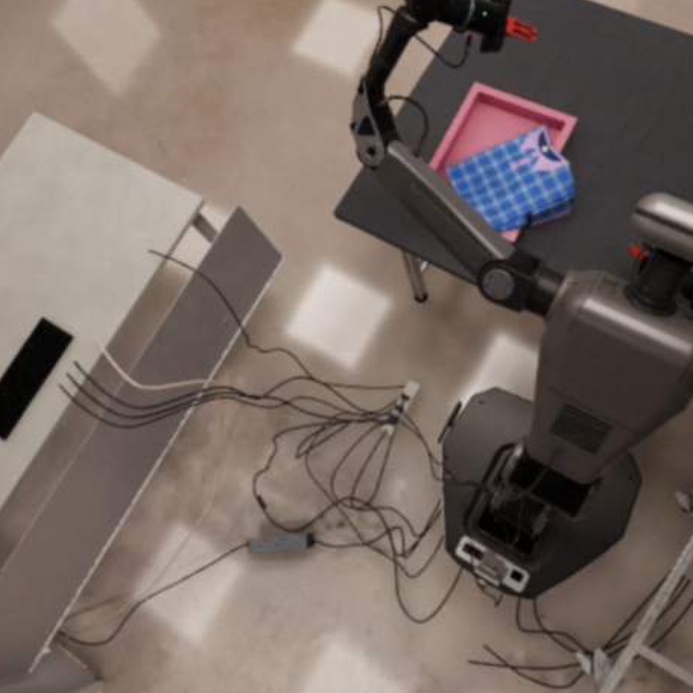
[request] The charger at (272,541) and the shirt at (500,184): which of them is farther from the lens? Answer in a sentence.
[reply] Of the pair the charger at (272,541) and the shirt at (500,184), the one farther out is the charger.
[request] Point (541,172) and point (544,637): which of them is farther from the lens? Answer in a sentence.
[reply] Of the pair point (541,172) and point (544,637), the one farther out is point (544,637).
[request] Point (312,563) and the pink container at (494,111): which of them is farther from the lens? Answer in a sentence.
[reply] Of the pair point (312,563) and the pink container at (494,111), the one farther out is point (312,563).
[request] The keyboard at (3,406) and point (426,0): which of them is farther from the lens? Answer in a sentence.
[reply] Of the pair the keyboard at (3,406) and point (426,0), the one farther out is the keyboard at (3,406).
[request] Point (380,347) and point (22,254): which of them is farther from the lens? Answer in a sentence.
[reply] Of the pair point (380,347) and point (22,254), the one farther out is point (380,347).
